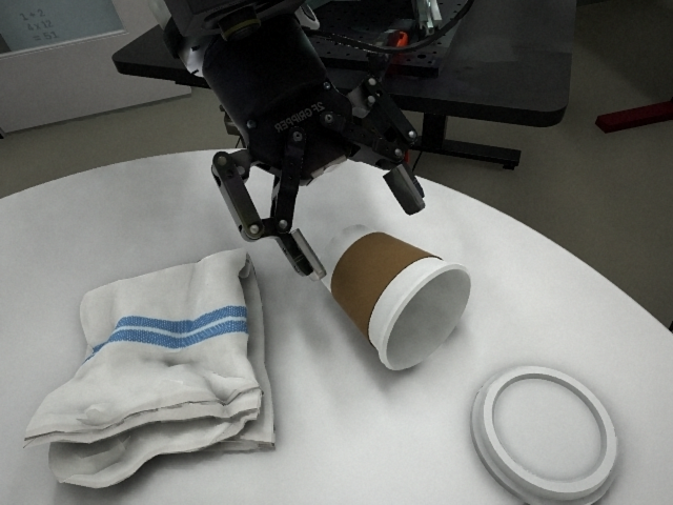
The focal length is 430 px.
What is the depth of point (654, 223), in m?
1.336
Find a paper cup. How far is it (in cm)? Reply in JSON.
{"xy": [382, 305], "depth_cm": 27.8}
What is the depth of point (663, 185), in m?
1.435
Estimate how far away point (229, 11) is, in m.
0.204
